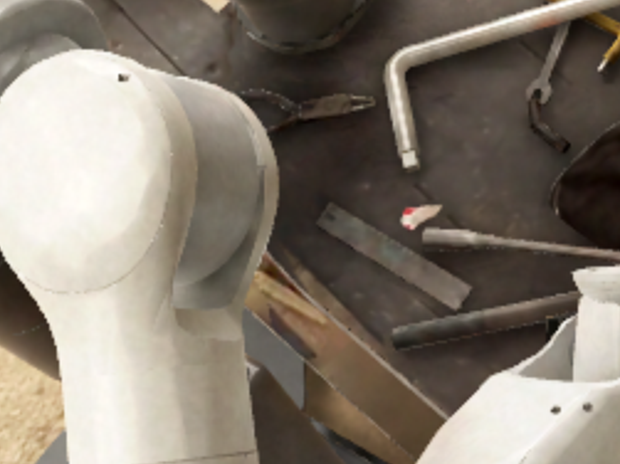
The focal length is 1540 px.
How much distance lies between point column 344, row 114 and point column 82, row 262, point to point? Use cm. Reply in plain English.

They're about 58.8cm apart.

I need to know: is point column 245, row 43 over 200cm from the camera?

Nope

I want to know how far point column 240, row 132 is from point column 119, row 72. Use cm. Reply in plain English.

About 8.2cm.

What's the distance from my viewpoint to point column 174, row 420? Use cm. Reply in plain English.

Point column 174, row 420 sits about 74.0cm away.

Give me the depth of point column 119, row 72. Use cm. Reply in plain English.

I'd say 74.1cm.

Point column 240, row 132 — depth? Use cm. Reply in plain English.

The camera is 79.8cm from point column 240, row 132.

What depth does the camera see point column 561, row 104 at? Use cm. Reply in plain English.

Roughly 126.0cm from the viewpoint.

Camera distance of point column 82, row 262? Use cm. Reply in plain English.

Depth: 74.0cm.

